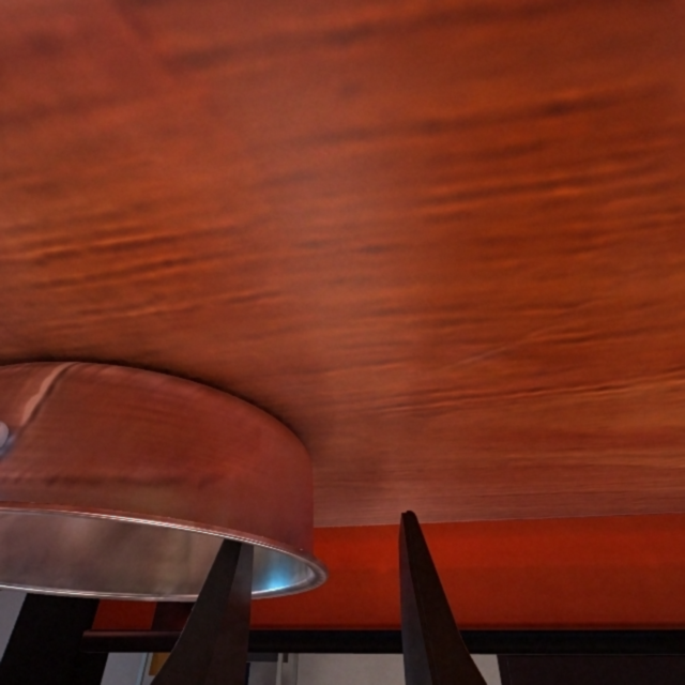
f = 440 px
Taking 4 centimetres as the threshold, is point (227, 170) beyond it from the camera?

yep

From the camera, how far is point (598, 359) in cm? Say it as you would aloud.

eight centimetres

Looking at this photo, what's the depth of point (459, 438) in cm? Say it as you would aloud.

eleven centimetres

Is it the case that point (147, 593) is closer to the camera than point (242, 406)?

nope

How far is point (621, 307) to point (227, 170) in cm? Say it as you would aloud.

six centimetres

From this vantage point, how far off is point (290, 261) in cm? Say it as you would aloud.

six centimetres

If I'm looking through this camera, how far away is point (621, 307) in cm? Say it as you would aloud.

seven centimetres

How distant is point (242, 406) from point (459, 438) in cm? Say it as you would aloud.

five centimetres

